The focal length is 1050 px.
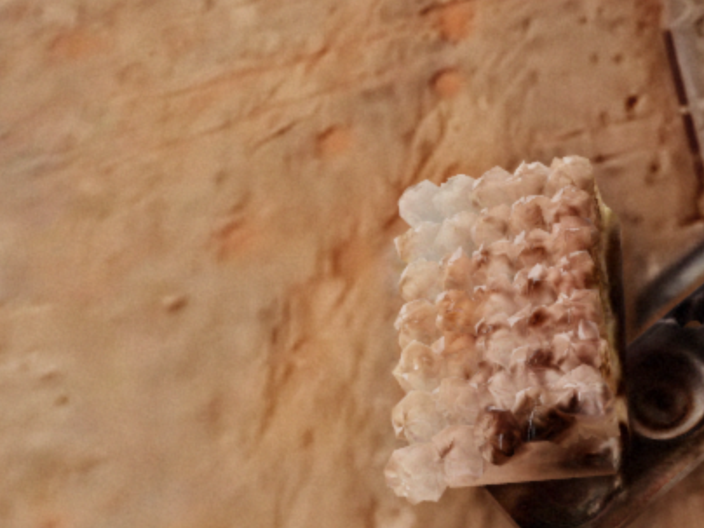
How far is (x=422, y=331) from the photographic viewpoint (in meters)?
0.24

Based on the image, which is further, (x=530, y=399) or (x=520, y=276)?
(x=520, y=276)

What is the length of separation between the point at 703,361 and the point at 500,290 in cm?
4.8

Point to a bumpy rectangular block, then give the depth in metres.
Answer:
(539,272), 0.231 metres

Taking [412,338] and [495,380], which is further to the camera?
[412,338]

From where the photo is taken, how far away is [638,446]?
8.83 inches

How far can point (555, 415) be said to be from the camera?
206 mm

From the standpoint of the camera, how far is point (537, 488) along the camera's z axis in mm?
229

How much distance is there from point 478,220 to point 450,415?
0.171ft

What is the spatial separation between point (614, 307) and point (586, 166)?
0.111 ft

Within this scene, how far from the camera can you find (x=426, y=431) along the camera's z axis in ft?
0.72

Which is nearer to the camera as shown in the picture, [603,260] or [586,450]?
[586,450]

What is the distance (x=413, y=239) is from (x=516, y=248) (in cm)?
2.8

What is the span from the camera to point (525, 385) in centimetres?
21.6

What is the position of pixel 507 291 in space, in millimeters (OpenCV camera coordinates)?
(35, 6, 232)

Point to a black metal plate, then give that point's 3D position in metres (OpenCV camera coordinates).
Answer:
(558, 521), at (0.045, 0.056, 0.224)

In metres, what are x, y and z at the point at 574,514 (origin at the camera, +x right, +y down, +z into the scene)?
(0.048, 0.054, 0.224)

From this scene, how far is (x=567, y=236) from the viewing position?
0.23 meters

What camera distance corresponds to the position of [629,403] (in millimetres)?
233
